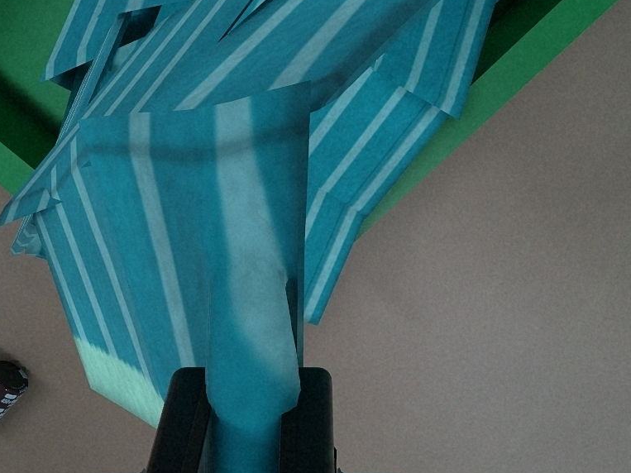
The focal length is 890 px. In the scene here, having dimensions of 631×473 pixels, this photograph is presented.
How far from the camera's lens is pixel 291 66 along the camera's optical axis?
0.523 ft

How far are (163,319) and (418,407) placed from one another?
53.2 cm

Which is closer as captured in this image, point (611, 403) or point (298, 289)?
point (298, 289)

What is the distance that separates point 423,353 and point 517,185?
0.464ft

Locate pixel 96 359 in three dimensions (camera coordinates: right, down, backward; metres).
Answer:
(-0.058, 0.032, -0.233)

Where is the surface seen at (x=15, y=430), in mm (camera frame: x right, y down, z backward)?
(-228, 147, -670)

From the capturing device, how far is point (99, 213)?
18.4 cm

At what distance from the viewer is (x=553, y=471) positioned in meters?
0.694

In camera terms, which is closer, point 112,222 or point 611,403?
point 112,222

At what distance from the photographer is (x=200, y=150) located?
13.2cm

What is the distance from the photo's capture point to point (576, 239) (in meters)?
0.614

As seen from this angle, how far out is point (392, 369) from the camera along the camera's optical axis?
25.74 inches

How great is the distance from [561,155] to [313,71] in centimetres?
46.8

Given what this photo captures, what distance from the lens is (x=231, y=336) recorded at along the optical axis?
117 mm

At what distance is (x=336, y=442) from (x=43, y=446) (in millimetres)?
224

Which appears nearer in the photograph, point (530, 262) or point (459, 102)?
point (459, 102)

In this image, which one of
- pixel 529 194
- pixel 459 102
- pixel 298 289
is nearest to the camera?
pixel 298 289

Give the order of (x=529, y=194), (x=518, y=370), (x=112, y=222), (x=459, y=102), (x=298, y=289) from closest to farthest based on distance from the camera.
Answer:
(x=298, y=289)
(x=112, y=222)
(x=459, y=102)
(x=529, y=194)
(x=518, y=370)

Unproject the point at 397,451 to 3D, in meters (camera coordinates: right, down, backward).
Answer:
(0.063, 0.165, -0.684)

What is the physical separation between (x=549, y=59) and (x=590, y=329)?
0.229m

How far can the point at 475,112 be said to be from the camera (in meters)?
0.511

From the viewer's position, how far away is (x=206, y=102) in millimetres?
165

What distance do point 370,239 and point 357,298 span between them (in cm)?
4.7
